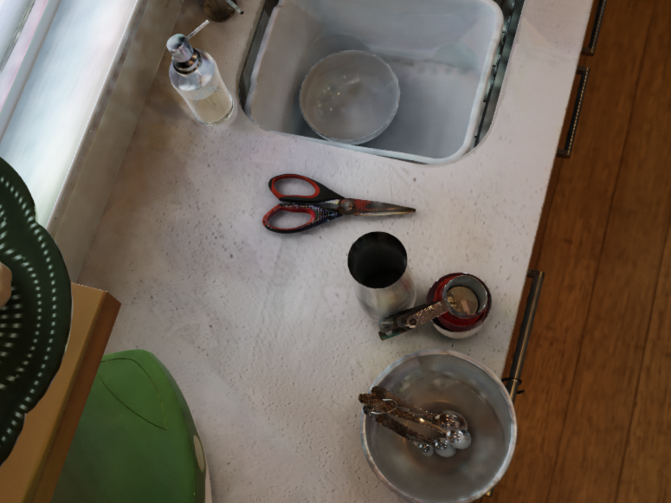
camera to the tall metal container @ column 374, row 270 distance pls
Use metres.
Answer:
The camera is 1.39 meters from the tall metal container @ column 374, row 270.
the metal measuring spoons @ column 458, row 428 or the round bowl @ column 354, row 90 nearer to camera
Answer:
I'd say the metal measuring spoons.
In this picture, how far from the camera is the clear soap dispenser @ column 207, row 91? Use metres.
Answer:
Roughly 1.42 meters from the viewpoint.
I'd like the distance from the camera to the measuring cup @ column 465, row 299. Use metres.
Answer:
1.34 meters.
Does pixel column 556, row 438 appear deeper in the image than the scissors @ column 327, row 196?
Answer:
Yes
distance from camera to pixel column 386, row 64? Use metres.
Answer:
The depth is 1.68 meters.
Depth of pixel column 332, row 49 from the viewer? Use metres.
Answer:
The camera is 1.79 meters from pixel column 332, row 49.
